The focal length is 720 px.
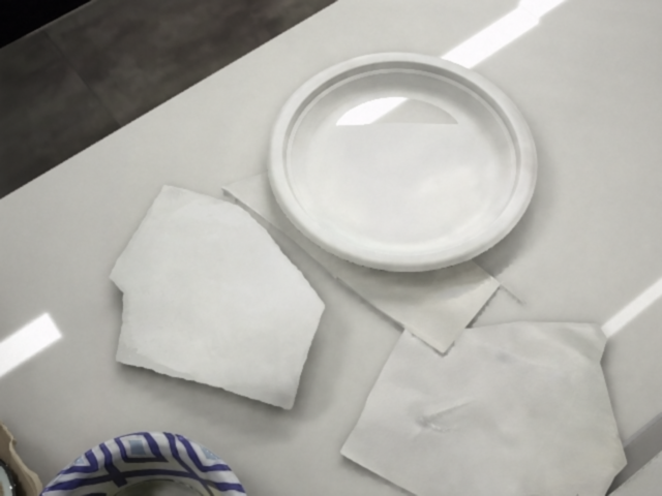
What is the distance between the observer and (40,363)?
0.549 metres

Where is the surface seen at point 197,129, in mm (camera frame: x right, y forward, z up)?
(-121, 647, 107)

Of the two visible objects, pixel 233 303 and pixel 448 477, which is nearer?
pixel 448 477

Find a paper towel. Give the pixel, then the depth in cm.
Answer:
(511, 410), 51.6 cm

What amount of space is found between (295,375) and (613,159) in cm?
33.6

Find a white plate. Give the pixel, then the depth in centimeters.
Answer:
(404, 187), 60.9 centimeters

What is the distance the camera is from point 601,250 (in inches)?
22.75

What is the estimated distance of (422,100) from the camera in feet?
2.145

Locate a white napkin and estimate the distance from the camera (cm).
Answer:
(217, 330), 53.8 cm

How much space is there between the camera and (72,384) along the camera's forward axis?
1.771 feet

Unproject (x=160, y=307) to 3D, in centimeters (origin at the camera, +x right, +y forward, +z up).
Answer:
(-13.2, 55.5, -4.6)

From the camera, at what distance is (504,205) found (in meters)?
0.580

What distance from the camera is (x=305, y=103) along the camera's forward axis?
2.080ft

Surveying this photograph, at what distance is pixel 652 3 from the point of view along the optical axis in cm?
70.0

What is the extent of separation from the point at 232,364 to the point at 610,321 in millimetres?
289

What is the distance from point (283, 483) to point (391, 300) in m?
0.159

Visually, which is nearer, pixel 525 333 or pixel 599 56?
pixel 525 333

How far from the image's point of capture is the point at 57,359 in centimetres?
55.0

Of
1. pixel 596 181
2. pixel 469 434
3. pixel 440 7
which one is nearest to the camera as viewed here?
pixel 469 434

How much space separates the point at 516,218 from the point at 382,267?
0.116 metres
